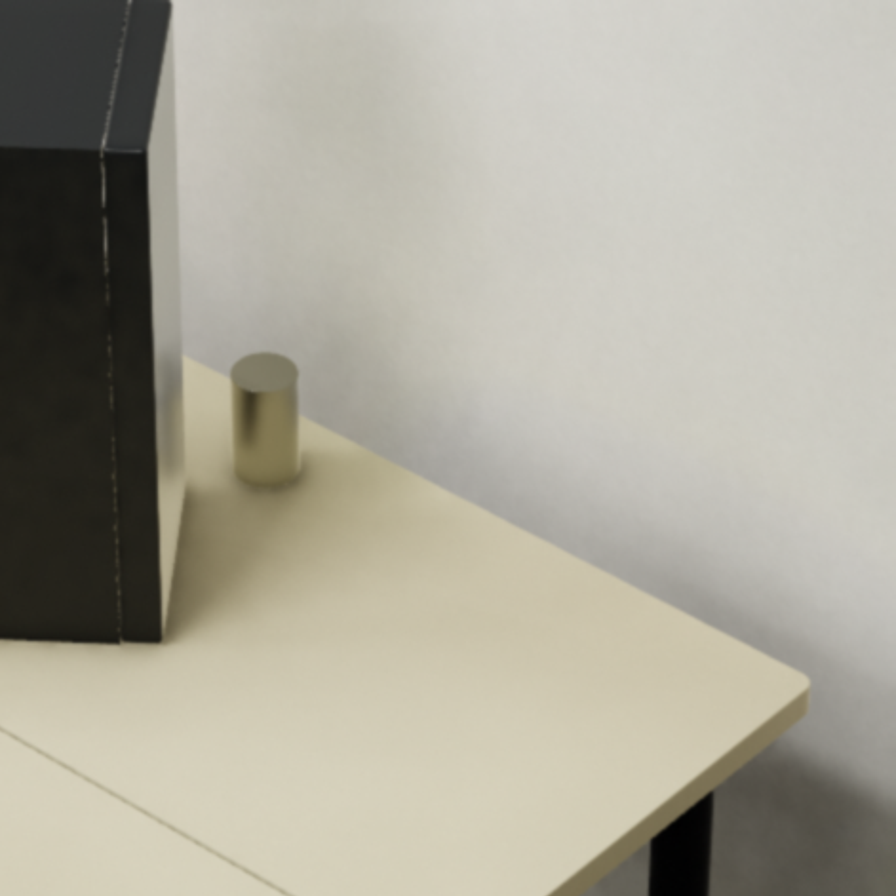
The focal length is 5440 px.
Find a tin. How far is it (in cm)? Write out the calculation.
Location: (259, 381)
Edge pixels: (265, 352), (265, 488)
Apparent span = 488 − 352 = 136 px
True span ≈ 10.0 cm
Depth = focal length × true span ÷ apparent span = 5440 × 10.0 ÷ 136 = 400.0 cm
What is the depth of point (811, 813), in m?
3.99
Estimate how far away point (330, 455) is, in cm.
398.8
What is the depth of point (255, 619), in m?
3.84
